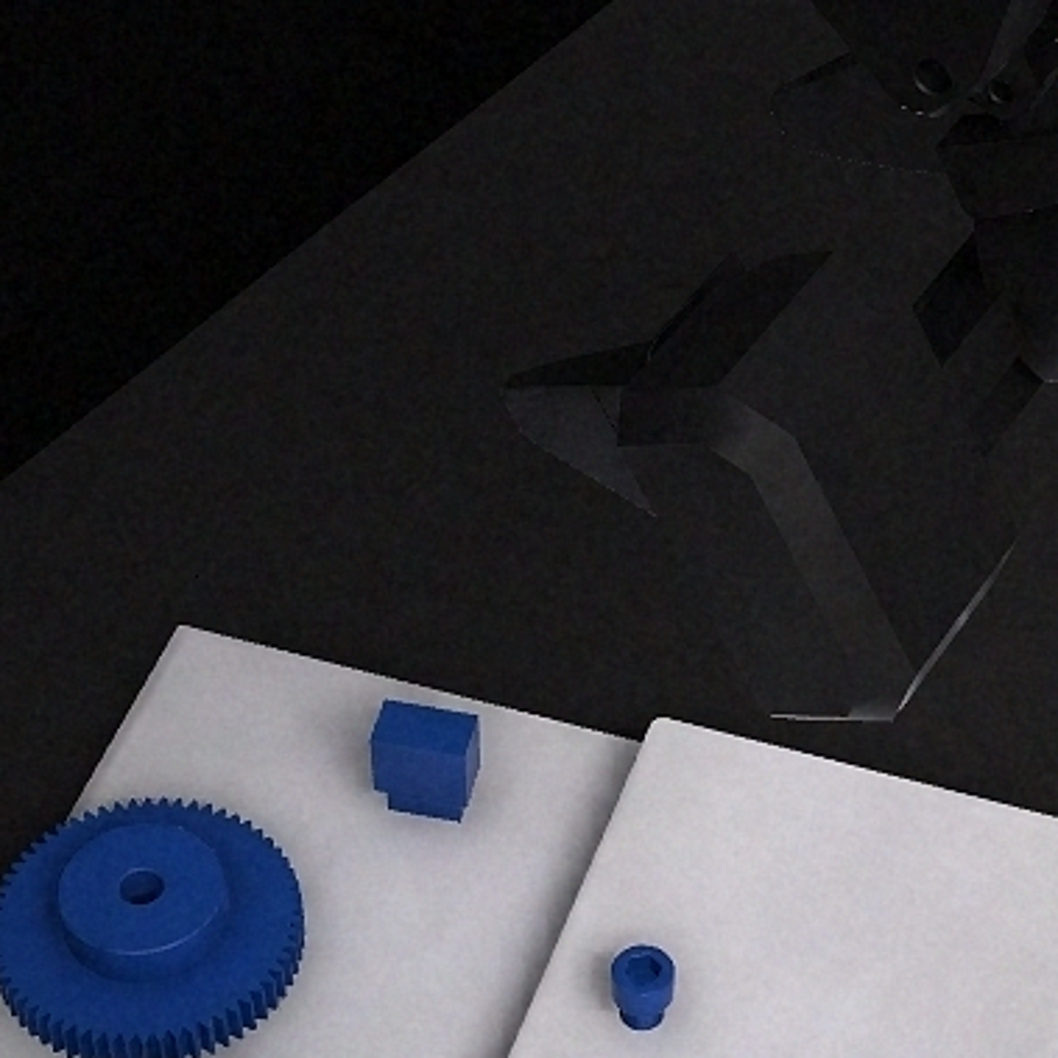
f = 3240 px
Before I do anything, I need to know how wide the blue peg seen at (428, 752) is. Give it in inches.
0.9in.

